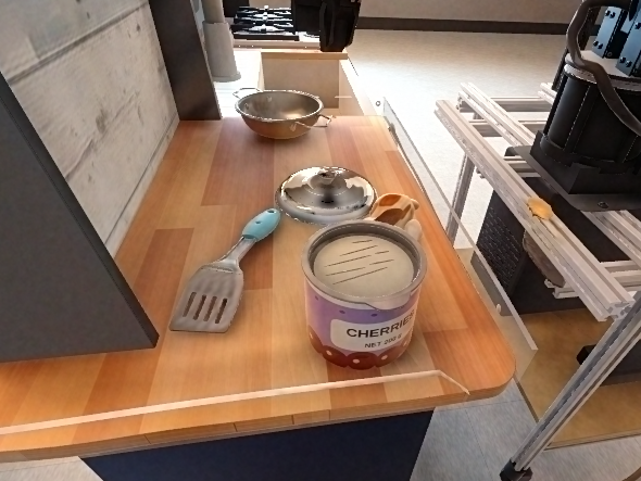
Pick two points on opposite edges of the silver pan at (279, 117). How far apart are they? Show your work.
True span: about 9.7 cm
Edges: (237, 111), (329, 117)
Apparent span = sqrt((329 - 237)^2 + (117 - 111)^2) = 92 px
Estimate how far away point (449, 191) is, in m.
1.389
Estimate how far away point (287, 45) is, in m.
0.724
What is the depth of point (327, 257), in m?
0.203
